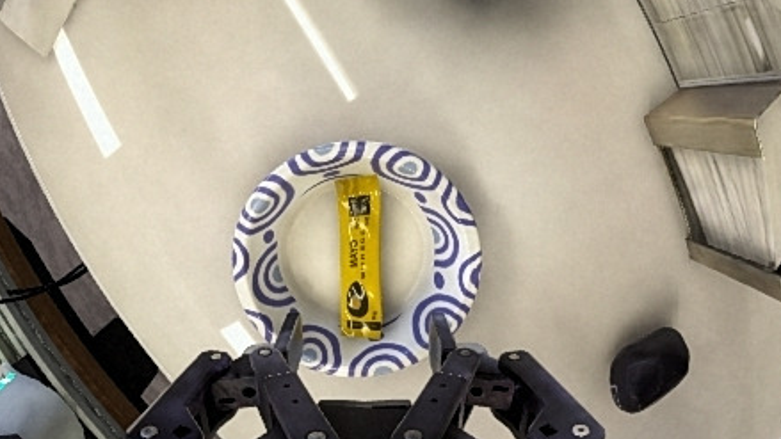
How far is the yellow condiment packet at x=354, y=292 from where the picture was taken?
Approx. 26.1 cm.
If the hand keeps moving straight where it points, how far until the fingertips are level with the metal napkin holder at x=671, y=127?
Approx. 5.3 cm.
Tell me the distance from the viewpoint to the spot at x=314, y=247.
Approx. 27.6 cm.
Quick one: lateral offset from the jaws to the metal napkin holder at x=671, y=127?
21.3 cm right.
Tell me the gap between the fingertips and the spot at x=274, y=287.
Approx. 8.6 cm.
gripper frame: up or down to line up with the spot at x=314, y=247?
Up.
